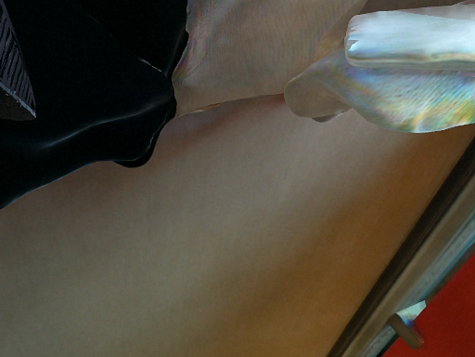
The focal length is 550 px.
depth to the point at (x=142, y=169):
46.6 cm.
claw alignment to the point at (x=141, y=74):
1.7 cm right and 8.2 cm up.
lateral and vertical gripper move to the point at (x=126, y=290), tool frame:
9.9 cm left and 6.0 cm down.
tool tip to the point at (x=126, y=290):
43.9 cm.
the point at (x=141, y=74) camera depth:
27.4 cm.
